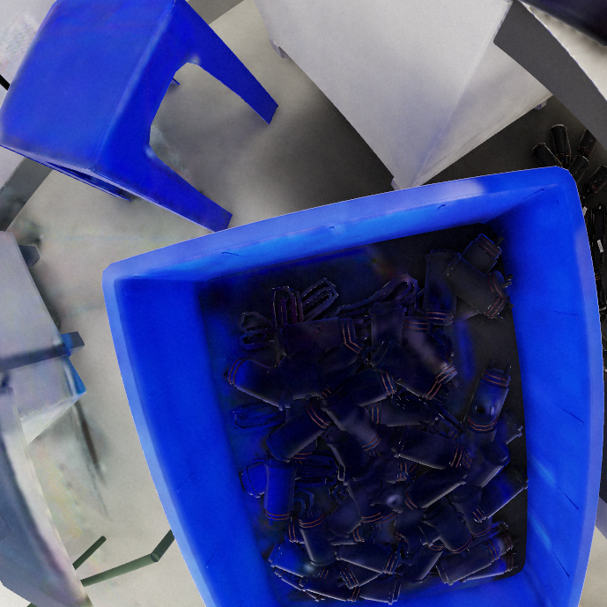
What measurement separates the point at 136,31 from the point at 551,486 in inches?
31.74

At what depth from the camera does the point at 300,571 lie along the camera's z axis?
17.96 inches

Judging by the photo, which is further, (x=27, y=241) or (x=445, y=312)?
(x=27, y=241)

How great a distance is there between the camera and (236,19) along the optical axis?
877mm

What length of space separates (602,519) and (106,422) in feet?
3.839

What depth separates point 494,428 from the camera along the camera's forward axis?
0.411m

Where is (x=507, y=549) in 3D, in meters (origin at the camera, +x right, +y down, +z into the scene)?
(0.294, 0.355, 0.432)

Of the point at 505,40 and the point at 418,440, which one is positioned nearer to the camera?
the point at 505,40

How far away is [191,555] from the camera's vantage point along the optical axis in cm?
34.8

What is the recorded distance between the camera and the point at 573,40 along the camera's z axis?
6.13 inches

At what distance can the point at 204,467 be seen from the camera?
429 millimetres

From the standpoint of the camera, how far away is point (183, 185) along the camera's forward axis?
66.8 centimetres

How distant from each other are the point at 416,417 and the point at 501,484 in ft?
0.498

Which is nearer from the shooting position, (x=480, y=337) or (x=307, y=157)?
(x=480, y=337)

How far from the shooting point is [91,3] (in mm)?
429

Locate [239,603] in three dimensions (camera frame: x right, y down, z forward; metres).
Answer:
(-0.085, 0.392, 0.400)

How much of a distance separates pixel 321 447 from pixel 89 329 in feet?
2.686
